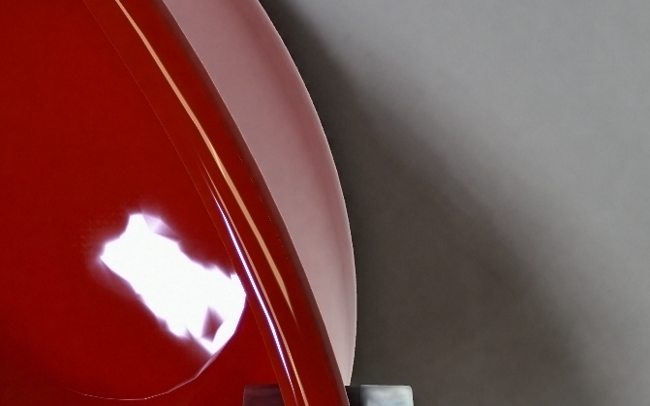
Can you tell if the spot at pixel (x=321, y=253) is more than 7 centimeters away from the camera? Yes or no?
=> Yes.
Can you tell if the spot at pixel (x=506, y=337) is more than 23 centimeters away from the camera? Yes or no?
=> No.
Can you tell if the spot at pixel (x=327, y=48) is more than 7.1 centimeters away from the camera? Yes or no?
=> Yes.
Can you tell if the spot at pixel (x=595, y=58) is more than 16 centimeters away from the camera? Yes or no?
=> No.
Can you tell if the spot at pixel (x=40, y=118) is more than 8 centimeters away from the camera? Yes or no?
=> Yes.
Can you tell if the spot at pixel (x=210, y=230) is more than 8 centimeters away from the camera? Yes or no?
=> Yes.
